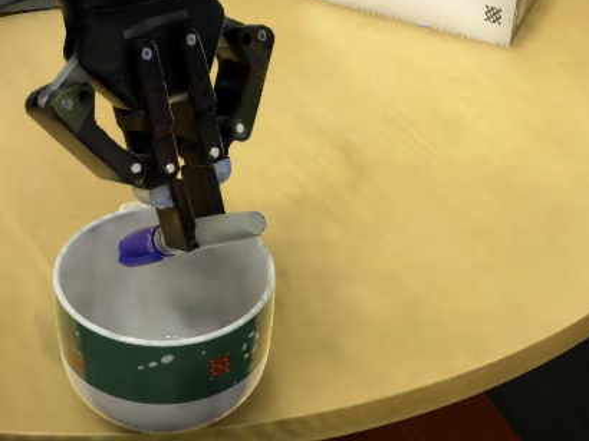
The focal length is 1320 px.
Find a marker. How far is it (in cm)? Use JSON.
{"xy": [227, 224], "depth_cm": 62.9}
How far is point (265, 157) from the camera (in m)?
0.964
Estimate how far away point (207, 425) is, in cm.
74.9
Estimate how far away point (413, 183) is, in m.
0.954
